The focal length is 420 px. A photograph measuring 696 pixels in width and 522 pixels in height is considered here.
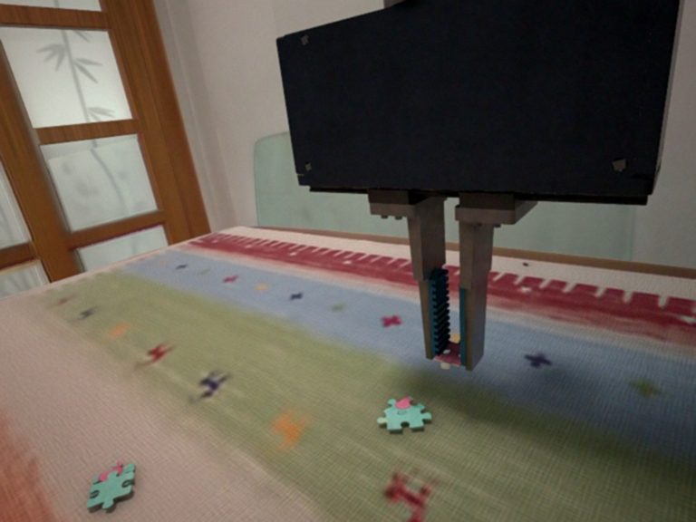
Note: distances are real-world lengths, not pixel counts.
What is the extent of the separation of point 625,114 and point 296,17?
163.2cm

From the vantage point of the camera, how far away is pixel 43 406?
1.001 feet

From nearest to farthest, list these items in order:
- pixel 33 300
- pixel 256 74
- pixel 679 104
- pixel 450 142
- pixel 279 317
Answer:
pixel 450 142, pixel 279 317, pixel 33 300, pixel 679 104, pixel 256 74

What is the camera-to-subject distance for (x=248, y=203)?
2095 millimetres

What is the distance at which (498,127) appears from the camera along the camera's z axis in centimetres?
16.0

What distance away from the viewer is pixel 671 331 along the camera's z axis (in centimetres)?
29.0

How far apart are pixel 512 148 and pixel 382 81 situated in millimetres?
62

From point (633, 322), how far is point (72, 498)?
0.369 metres

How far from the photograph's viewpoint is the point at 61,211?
1727mm

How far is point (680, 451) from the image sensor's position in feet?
0.652

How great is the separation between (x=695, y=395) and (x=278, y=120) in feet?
5.671

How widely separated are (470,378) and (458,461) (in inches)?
2.73

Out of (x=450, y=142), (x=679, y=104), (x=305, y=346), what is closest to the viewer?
(x=450, y=142)

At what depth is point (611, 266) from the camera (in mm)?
401

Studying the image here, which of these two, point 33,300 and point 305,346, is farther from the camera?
point 33,300

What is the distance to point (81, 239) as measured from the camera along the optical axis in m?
1.794

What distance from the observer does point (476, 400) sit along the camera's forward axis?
0.251 meters

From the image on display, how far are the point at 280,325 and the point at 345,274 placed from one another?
0.121m

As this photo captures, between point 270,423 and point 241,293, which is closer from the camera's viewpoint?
point 270,423

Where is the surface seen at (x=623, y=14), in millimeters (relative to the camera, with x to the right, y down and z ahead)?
(83, -74, 128)

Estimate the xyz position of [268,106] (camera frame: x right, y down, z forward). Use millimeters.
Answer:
(-330, -644, 1769)

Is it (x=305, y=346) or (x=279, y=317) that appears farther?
(x=279, y=317)

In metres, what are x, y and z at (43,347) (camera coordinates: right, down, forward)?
(-0.285, 0.081, 0.398)
